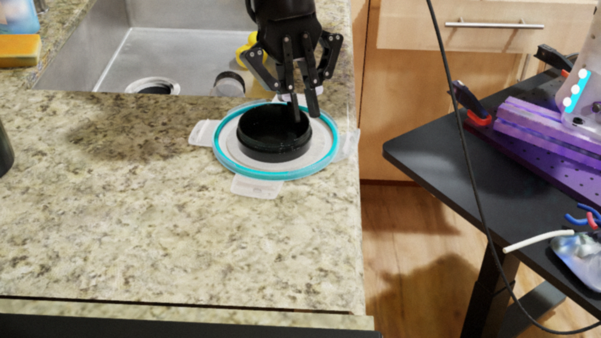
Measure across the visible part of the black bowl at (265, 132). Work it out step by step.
Actual span ~ 9.5 cm
Opposite edges: (235, 133), (312, 133)
Apparent span = 312 - 235 = 77 px
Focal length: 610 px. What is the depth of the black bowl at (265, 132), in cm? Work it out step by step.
Distance from the camera = focal length * actual span / apparent span = 610 * 9.5 / 77 = 75.3 cm
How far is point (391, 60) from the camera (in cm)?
165.5
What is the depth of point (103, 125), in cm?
81.3
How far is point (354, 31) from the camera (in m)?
1.609
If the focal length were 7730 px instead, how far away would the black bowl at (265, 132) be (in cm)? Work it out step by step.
Distance from the camera = focal length * actual span / apparent span = 7730 * 9.5 / 77 = 953.7 cm
